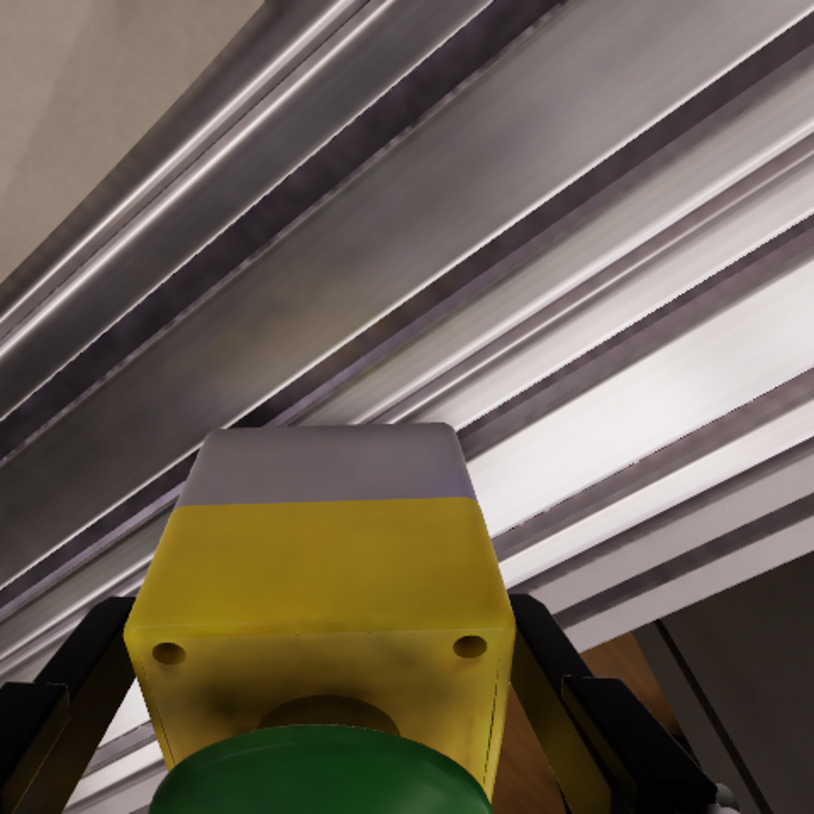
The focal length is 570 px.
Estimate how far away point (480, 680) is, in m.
0.106
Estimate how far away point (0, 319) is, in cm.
14.5
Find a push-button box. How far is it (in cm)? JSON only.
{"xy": [324, 555], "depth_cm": 11.3}
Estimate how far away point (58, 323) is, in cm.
14.5
